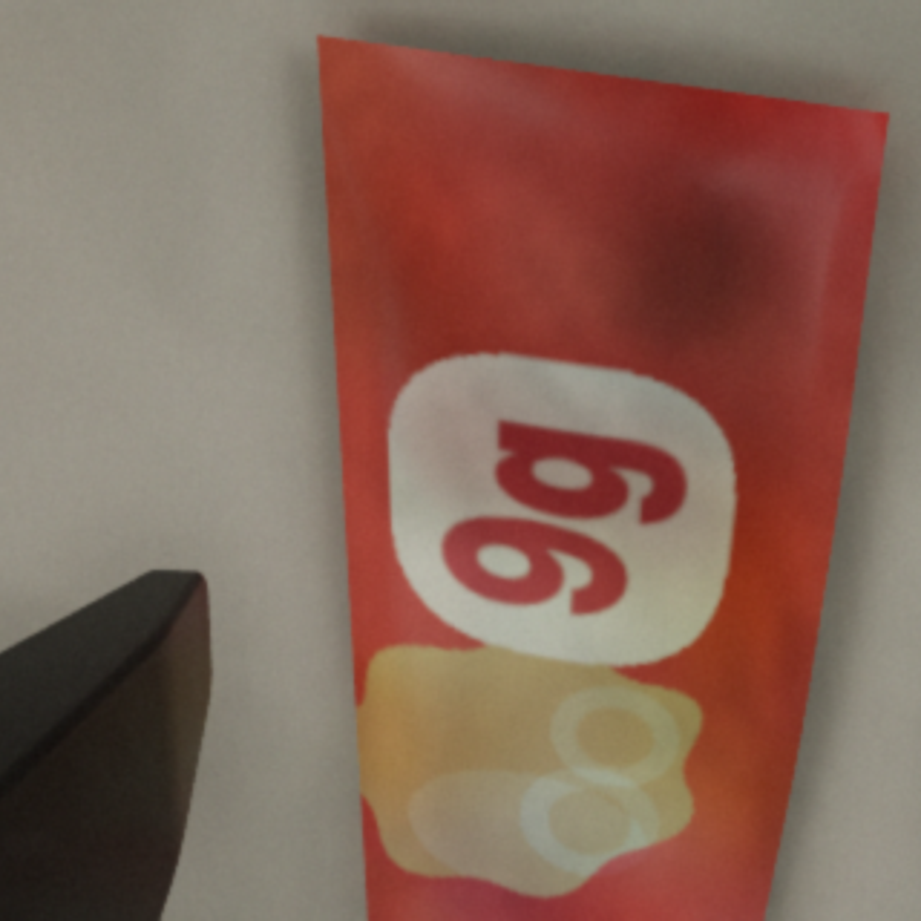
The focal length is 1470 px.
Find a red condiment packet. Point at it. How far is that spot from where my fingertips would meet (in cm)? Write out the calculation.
Where the fingertips would meet: at (595, 647), depth ≈ 11.2 cm
Red condiment packet: at (562, 651), depth ≈ 12.4 cm
Forward = object depth - fingertip depth = 12.4 - 11.2 = 1.2 cm
Right of the fingertips ≈ -0.2 cm
Down from the fingertips ≈ 0.2 cm
Straight-line distance = √(forward² + right² + down²) = √(1.2² + (-0.2)² + 0.2²) = 1.2 cm
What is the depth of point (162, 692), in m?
0.094
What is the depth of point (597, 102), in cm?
11.6
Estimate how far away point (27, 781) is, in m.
0.074
